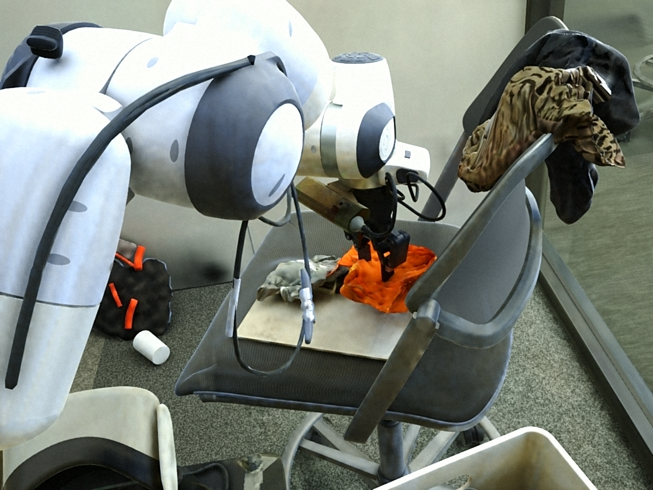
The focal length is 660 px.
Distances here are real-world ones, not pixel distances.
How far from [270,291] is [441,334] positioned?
377 mm

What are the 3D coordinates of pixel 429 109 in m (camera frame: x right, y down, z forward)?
(0.335, -0.440, 2.136)

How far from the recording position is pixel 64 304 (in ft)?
1.180

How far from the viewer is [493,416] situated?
5.995ft

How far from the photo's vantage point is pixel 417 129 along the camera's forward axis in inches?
85.59

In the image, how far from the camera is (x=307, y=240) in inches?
50.69

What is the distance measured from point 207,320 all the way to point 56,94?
6.485ft

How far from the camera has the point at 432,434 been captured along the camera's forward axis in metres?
1.802

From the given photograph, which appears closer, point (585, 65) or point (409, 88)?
point (585, 65)

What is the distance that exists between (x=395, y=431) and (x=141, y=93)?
1.052 m

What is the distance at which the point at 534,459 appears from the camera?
79.2 cm

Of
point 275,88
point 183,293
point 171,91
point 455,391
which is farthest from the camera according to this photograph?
point 183,293

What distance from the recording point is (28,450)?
0.680m

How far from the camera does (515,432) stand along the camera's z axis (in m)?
0.766

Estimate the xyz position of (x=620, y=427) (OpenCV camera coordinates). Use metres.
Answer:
(0.783, 0.485, 1.751)

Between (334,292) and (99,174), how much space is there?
78.2 centimetres

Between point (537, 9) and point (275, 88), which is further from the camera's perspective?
point (537, 9)
